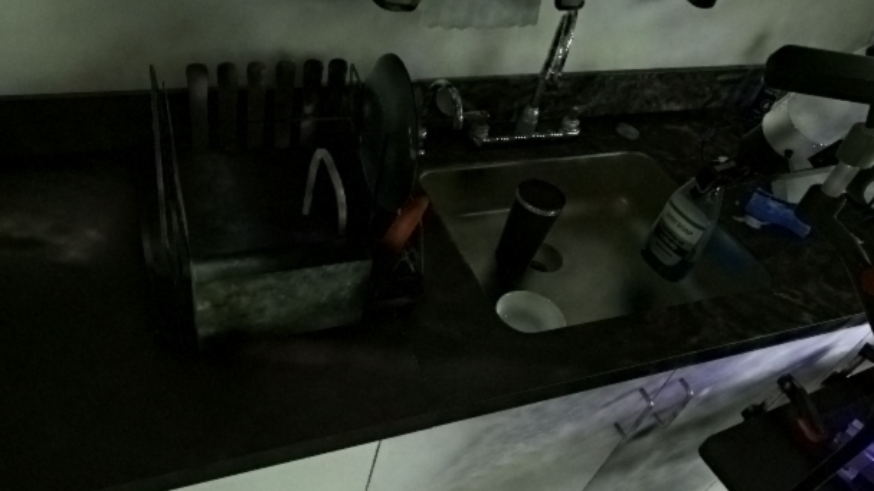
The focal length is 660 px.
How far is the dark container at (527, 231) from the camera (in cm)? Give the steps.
True size ≈ 17.5 cm
Opposite edges: (505, 267), (547, 183)
Size in the image = sqrt((547 - 505)^2 + (267 - 183)^2) = 94 px
Distance = focal length * true size / size in the image = 660 * 17.5 / 94 = 122.9 cm
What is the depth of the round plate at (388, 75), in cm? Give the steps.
True size ≈ 20.6 cm
Opposite edges: (388, 53), (388, 211)
Size in the image = 211 - 53 = 158 px
Distance = focal length * true size / size in the image = 660 * 20.6 / 158 = 86.1 cm
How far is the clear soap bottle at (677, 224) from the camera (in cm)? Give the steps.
True size ≈ 9.4 cm
Opposite edges: (659, 215), (708, 239)
Size in the image = sqrt((708 - 659)^2 + (239 - 215)^2) = 55 px
Distance = focal length * true size / size in the image = 660 * 9.4 / 55 = 112.8 cm
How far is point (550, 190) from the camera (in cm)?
119.9
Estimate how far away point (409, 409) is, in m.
0.82
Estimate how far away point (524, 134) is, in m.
1.28
